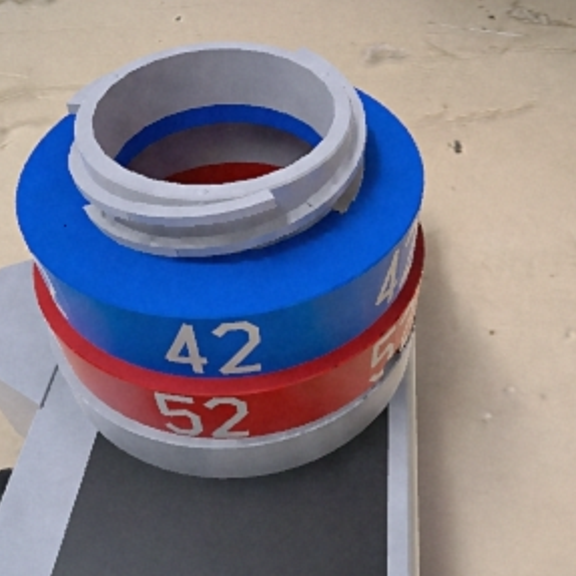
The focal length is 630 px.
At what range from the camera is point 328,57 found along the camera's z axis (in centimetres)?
26.0

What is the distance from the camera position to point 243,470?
0.098m

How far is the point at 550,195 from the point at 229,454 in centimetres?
14.7

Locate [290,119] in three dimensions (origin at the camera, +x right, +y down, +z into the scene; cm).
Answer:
(0.1, -2.6, 10.8)

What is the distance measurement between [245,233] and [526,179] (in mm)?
148

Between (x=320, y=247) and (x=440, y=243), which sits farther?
(x=440, y=243)

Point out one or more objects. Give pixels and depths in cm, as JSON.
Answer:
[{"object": "red ring", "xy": [203, 418], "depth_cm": 9.0}, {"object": "step ring", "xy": [277, 306], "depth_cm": 7.8}]

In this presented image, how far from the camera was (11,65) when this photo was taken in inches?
10.35

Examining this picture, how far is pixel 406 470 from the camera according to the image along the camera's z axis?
3.92 inches

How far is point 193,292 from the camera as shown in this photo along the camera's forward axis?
0.080 metres

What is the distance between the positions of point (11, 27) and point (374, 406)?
25.5 cm

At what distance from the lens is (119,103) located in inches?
3.92

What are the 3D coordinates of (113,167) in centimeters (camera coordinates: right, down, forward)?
(-2.2, -1.4, 8.3)

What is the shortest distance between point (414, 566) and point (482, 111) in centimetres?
18.1

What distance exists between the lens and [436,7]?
28.6 cm

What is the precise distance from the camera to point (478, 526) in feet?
0.408
